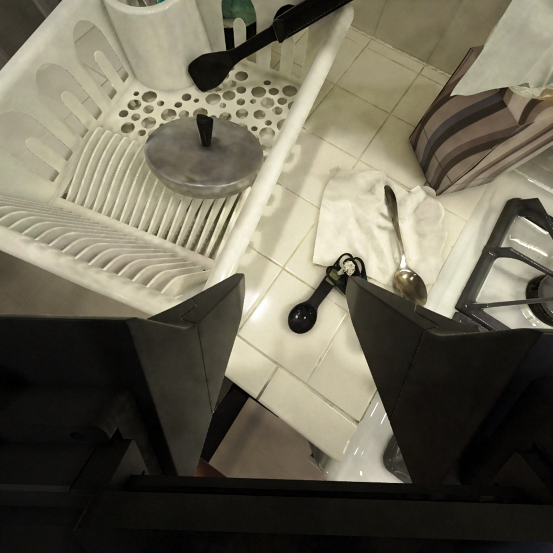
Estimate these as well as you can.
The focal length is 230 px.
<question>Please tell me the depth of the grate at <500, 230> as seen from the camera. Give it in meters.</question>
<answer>0.362 m</answer>
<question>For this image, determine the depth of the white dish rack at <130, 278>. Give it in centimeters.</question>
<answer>23.9 cm</answer>
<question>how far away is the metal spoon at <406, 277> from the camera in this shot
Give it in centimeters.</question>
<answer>33.2 cm</answer>
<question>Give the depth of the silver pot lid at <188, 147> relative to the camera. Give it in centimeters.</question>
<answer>30.3 cm</answer>
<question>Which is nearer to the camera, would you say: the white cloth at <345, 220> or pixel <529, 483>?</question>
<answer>pixel <529, 483></answer>
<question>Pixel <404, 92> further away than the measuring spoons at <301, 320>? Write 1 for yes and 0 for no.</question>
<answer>1</answer>
